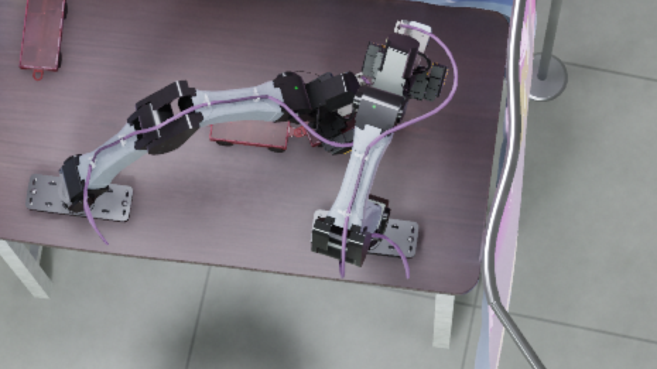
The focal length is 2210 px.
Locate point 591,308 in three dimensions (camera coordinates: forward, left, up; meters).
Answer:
(4.915, -0.586, -0.277)

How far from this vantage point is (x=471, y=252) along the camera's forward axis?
4195 millimetres

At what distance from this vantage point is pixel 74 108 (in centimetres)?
429.4

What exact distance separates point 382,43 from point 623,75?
938 millimetres

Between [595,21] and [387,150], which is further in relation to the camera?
[595,21]

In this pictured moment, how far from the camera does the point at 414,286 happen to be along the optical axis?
13.721 ft

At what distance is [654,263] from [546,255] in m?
0.24

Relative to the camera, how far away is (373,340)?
4915 mm

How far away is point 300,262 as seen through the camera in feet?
13.78

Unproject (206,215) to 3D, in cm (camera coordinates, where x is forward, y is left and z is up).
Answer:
(423.1, 23.2, -5.9)

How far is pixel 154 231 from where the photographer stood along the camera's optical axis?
166.40 inches

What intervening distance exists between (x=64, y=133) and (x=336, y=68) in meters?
0.54

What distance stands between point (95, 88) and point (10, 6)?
24.1cm

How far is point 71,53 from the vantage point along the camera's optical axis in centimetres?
432.3

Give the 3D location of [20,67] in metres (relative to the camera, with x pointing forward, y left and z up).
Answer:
(4.275, 0.594, 0.226)

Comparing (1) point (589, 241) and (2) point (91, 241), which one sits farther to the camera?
(1) point (589, 241)

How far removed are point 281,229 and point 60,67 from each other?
54.2 centimetres

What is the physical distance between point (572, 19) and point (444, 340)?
2.729 feet

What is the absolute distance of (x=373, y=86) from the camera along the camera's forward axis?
3780 millimetres

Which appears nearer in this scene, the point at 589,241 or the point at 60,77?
the point at 60,77

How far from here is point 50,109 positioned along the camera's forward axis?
14.091 feet
